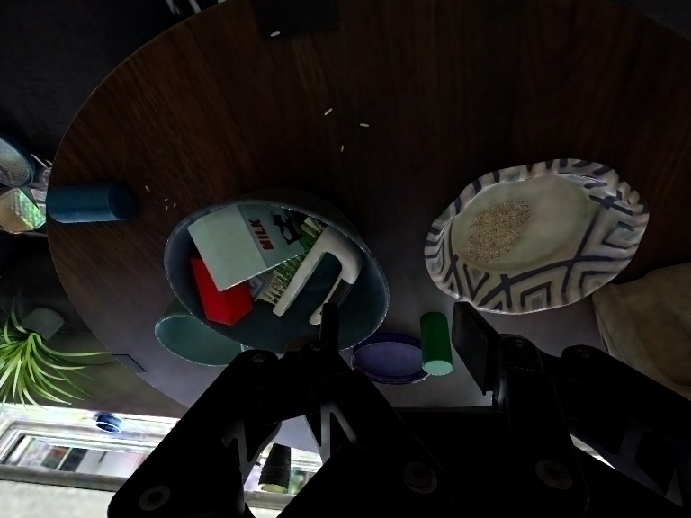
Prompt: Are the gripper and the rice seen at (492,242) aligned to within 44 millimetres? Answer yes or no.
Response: no

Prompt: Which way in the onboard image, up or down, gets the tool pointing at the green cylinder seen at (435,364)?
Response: down

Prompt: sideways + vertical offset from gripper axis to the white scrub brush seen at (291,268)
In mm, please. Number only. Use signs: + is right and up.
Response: (-66, -21)

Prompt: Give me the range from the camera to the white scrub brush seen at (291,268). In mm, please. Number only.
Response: 309

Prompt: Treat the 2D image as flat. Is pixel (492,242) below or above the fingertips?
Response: above

